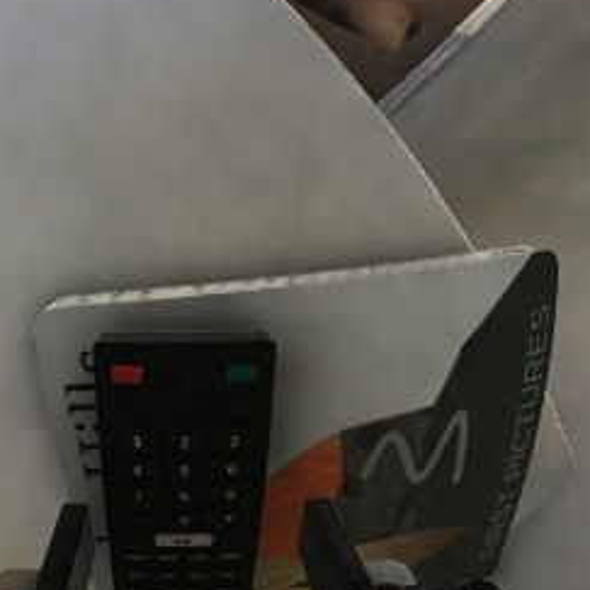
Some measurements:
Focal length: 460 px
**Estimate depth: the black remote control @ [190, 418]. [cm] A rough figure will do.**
Approximately 11 cm.

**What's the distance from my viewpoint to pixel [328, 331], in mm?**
Approximately 138 mm.

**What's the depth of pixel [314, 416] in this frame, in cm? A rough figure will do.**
Approximately 14 cm.

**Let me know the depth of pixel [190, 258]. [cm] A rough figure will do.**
Approximately 14 cm.

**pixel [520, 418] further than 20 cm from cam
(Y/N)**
N.

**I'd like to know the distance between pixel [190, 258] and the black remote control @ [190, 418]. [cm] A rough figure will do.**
Approximately 5 cm.

